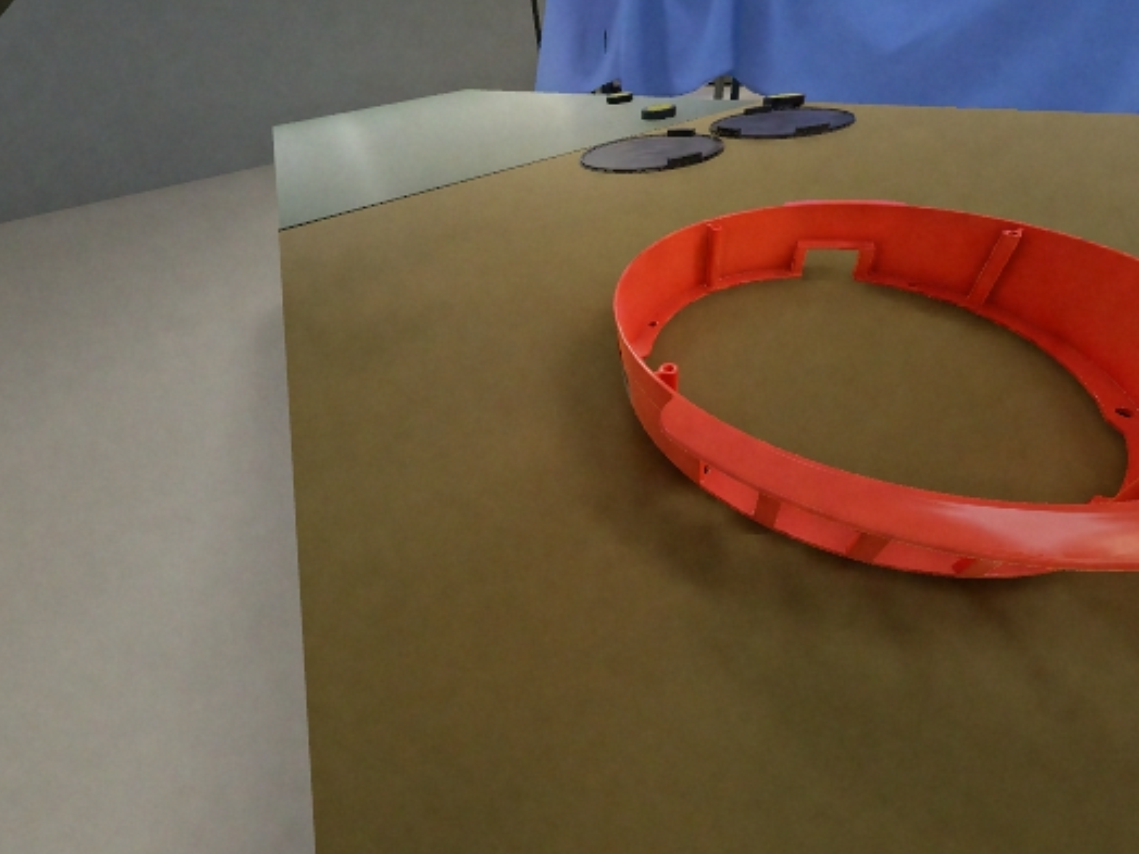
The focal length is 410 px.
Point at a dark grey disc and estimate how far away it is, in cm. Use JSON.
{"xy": [829, 118], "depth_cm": 62.0}
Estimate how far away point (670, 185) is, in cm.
47.1
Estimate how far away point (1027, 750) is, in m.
0.10
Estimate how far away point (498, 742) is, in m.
0.11
